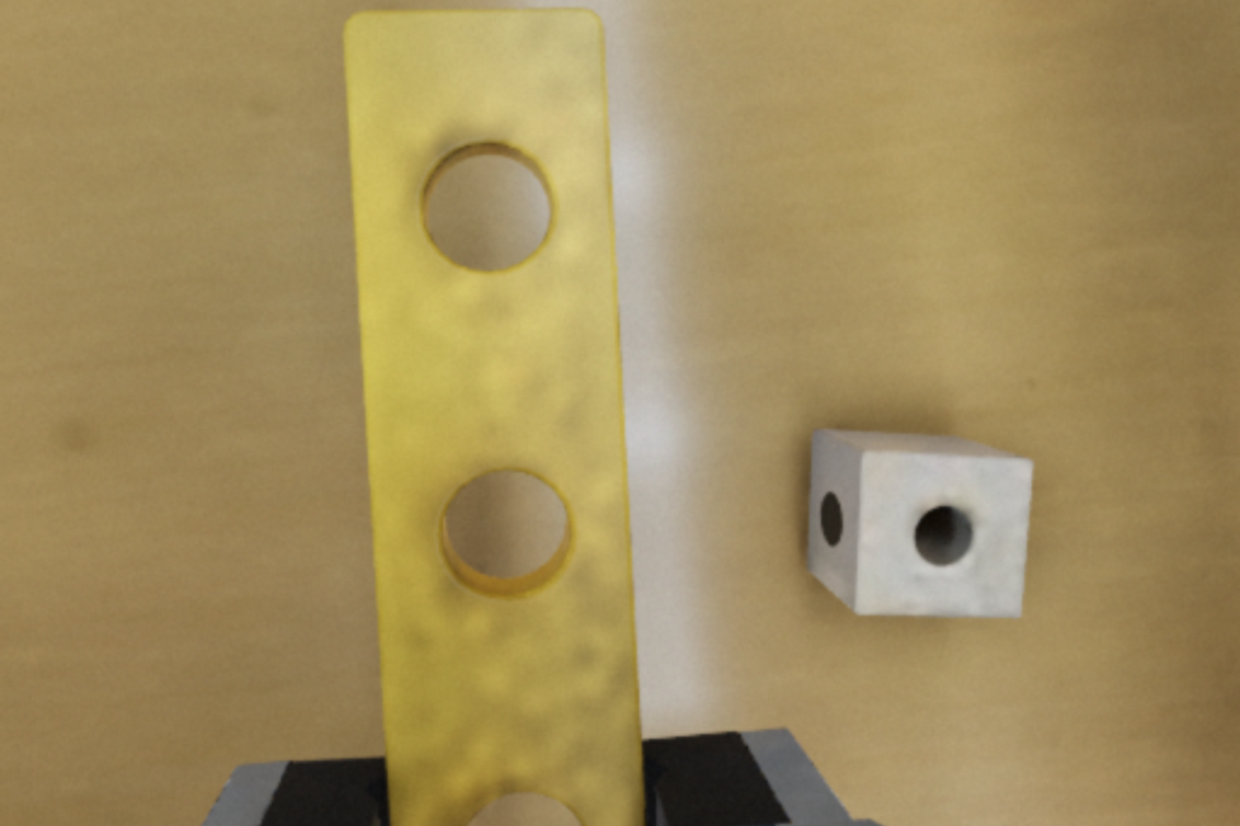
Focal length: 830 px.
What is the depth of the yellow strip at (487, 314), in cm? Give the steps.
Real size ≈ 7.2 cm
Edge pixels: (472, 10), (513, 794)
Size in the image = √((513 − 472)² + (794 − 10)²) = 785 px
Distance = focal length × real size ÷ size in the image = 830 × 7.2 ÷ 785 = 7.6 cm
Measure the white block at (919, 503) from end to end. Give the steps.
Real size ≈ 3.6 cm
Edge pixels: (914, 615), (923, 433)
Size in the image = √((923 − 914)² + (615 − 433)²) = 182 px
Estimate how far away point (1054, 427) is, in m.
0.173
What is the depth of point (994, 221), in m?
0.170
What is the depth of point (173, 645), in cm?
17.2
